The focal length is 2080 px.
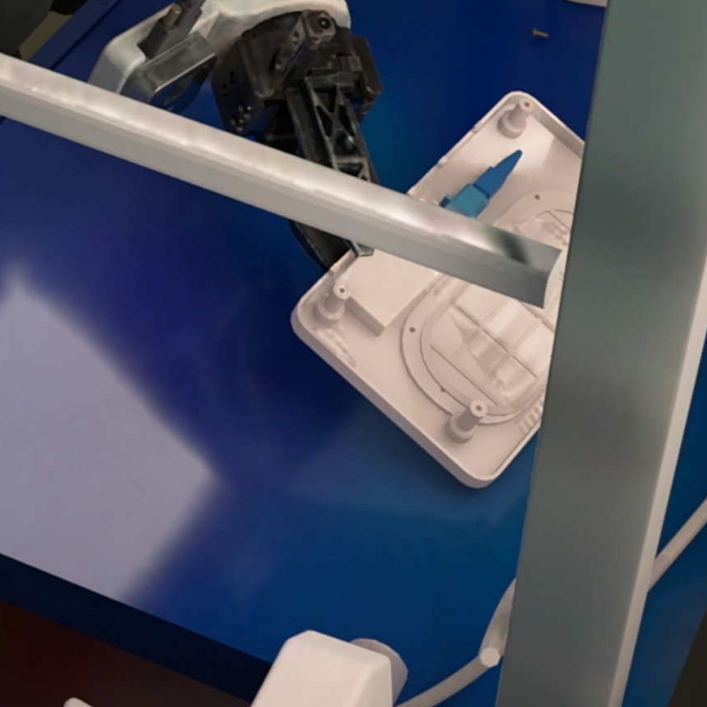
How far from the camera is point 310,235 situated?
86.2cm

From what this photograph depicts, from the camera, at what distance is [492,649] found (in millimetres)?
634

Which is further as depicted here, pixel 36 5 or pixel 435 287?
pixel 36 5

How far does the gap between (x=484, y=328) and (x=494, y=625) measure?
0.225 m

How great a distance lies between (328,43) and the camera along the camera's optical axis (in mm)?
866

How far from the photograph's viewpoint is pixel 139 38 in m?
0.835

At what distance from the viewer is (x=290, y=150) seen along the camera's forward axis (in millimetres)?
885

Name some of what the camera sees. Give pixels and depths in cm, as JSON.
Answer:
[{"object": "blue fiber connector", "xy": [485, 187], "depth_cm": 88.9}]

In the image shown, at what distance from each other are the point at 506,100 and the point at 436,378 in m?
0.148

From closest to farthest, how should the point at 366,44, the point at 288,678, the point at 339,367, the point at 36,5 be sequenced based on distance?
the point at 288,678
the point at 339,367
the point at 366,44
the point at 36,5

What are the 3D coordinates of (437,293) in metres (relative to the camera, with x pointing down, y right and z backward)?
(-0.025, 0.035, -0.860)

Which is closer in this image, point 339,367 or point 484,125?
point 339,367

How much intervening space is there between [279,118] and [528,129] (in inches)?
4.63

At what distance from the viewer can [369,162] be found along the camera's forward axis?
863 mm

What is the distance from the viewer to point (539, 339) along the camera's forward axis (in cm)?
86.8

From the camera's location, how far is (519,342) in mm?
862

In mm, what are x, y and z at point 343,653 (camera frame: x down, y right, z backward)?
(98, -3, -683)
